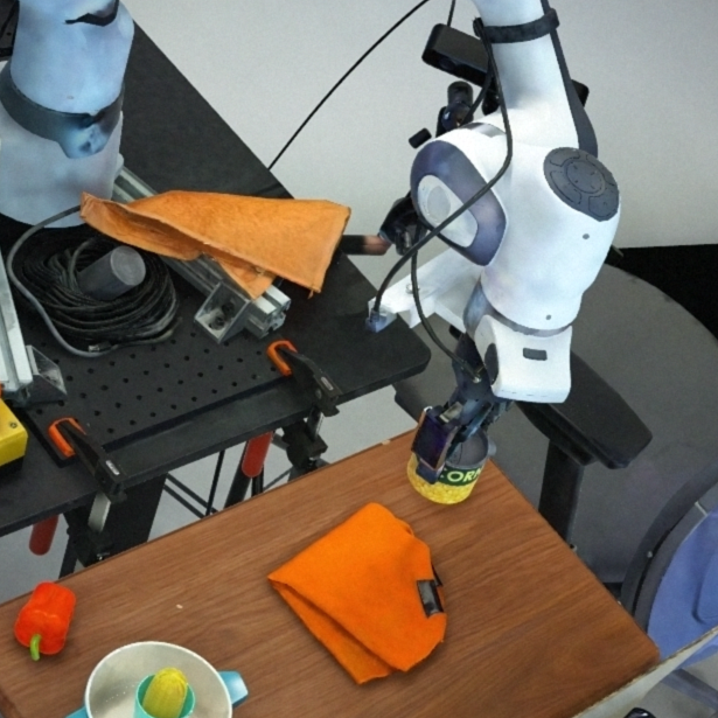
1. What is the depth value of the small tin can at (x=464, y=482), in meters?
1.70 m
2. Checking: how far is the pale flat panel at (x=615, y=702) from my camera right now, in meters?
1.67 m
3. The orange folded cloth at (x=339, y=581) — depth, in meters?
1.76 m
